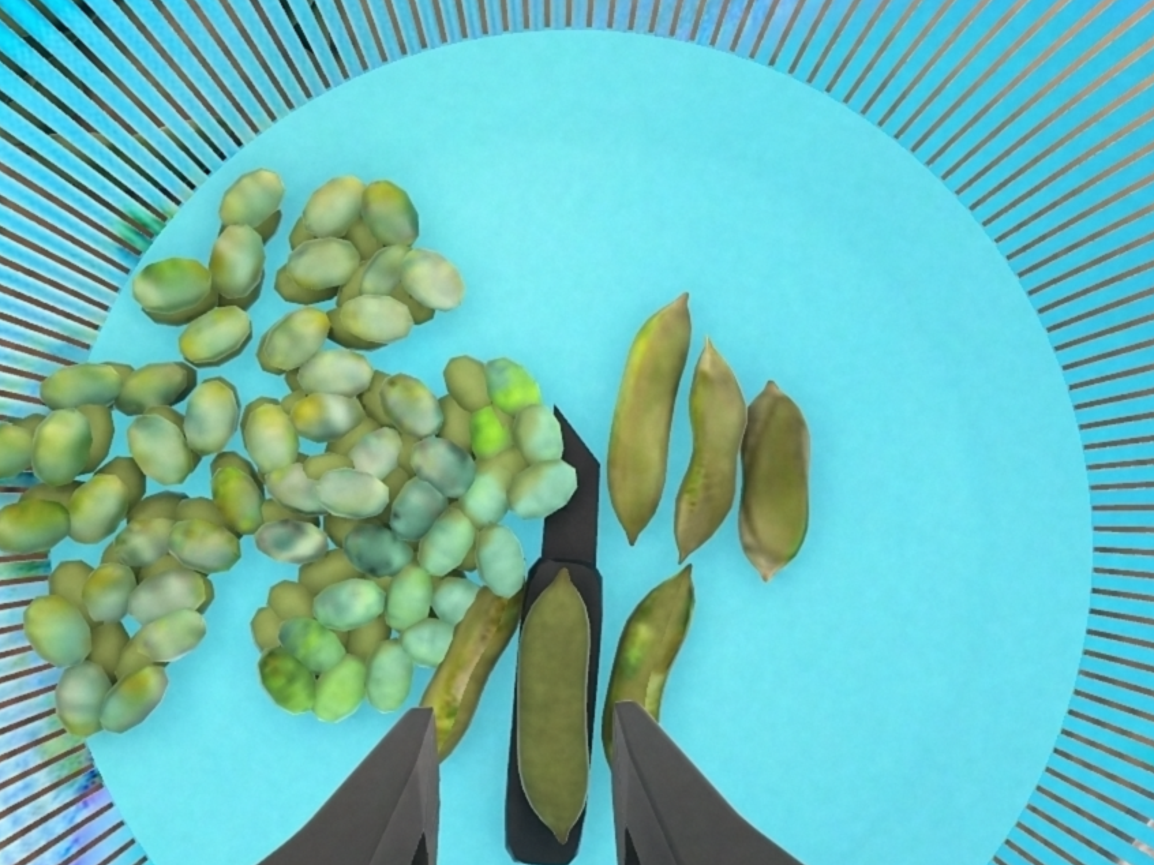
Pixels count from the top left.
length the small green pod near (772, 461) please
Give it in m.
0.037 m
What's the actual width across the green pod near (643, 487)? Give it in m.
0.012 m
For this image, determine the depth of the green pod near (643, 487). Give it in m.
0.176 m
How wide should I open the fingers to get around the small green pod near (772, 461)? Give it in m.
0.013 m
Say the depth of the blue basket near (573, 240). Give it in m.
0.186 m
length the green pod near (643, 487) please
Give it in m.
0.044 m
